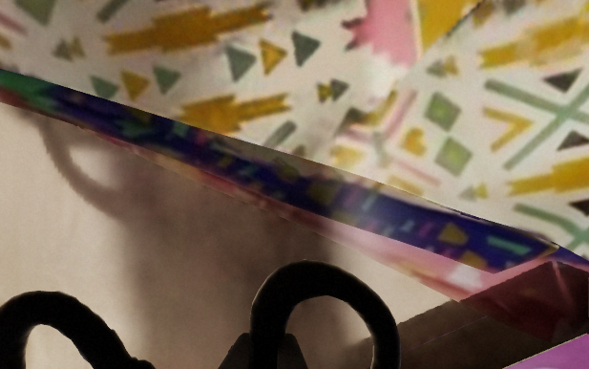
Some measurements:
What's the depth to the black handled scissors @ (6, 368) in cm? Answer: Approximately 11.4 cm.
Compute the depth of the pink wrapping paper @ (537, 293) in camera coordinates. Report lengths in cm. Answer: Approximately 19.7 cm.
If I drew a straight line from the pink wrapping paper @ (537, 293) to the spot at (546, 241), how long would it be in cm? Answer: Approximately 2.2 cm.
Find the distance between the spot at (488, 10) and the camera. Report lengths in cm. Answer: Approximately 15.5 cm.
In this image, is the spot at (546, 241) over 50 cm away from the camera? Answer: Nope.
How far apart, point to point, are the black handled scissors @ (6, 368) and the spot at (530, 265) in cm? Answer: Approximately 16.6 cm.
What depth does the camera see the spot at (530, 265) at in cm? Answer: Approximately 19.2 cm.
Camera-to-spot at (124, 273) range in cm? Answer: Approximately 19.3 cm.
